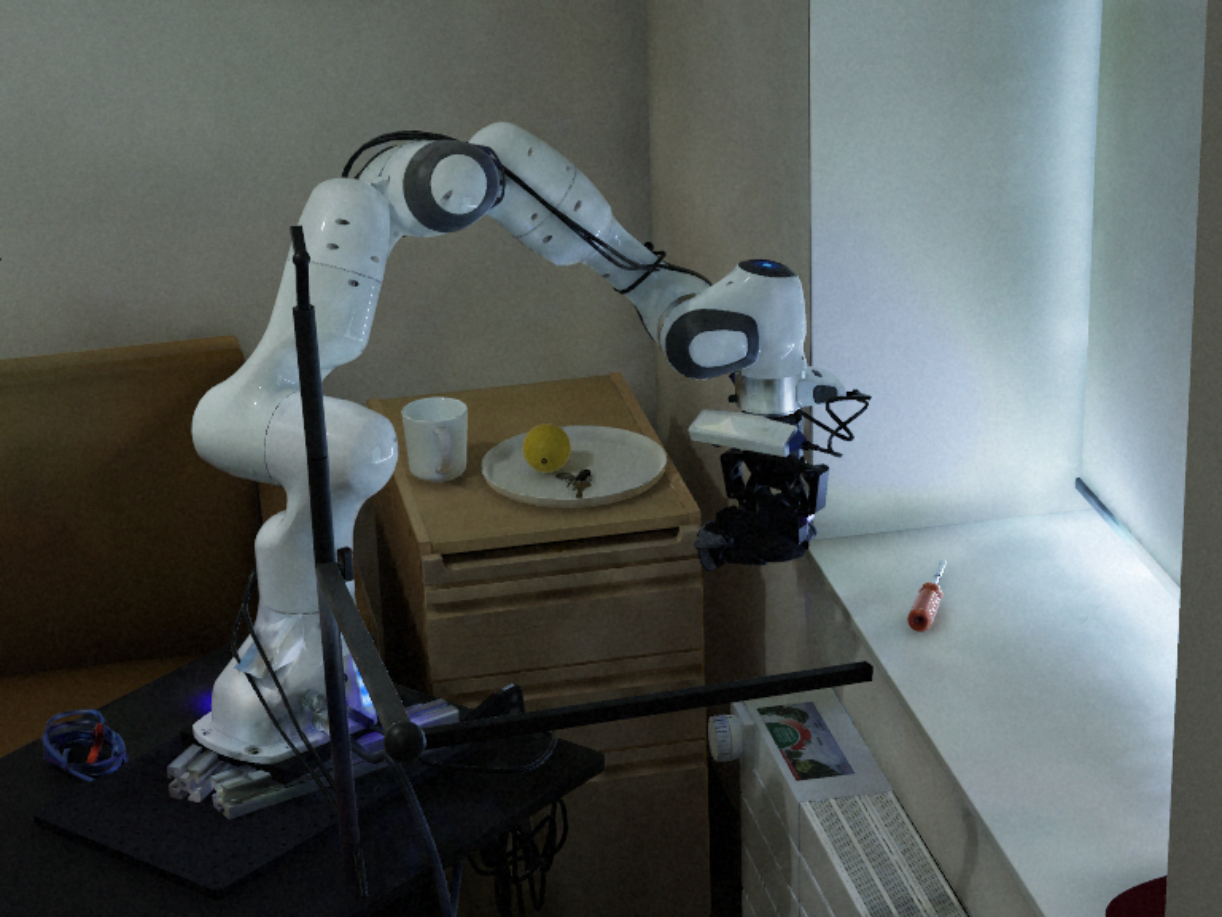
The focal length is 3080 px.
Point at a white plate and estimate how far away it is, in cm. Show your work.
Pixel: (637, 456)
Opposite edges: (480, 466), (664, 466)
Size in pixels = 664 - 480 = 184 px
Real size ≈ 26.2 cm
Depth = focal length × real size / size in pixels = 3080 × 26.2 / 184 = 438.6 cm
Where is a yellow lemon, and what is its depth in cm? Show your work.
Pixel: (544, 448)
Opposite edges: (529, 431), (563, 464)
Size in pixels = √((563 - 529)² + (464 - 431)²) = 47 px
Real size ≈ 6.6 cm
Depth = focal length × real size / size in pixels = 3080 × 6.6 / 47 = 432.5 cm
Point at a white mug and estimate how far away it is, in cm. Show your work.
Pixel: (444, 452)
Opposite edges: (406, 439), (466, 439)
Size in pixels = 466 - 406 = 60 px
Real size ≈ 8.5 cm
Depth = focal length × real size / size in pixels = 3080 × 8.5 / 60 = 436.3 cm
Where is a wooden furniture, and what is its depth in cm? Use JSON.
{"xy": [595, 548], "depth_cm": 422.2}
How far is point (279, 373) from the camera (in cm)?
343.9
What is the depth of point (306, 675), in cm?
348.5
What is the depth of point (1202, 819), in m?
2.733
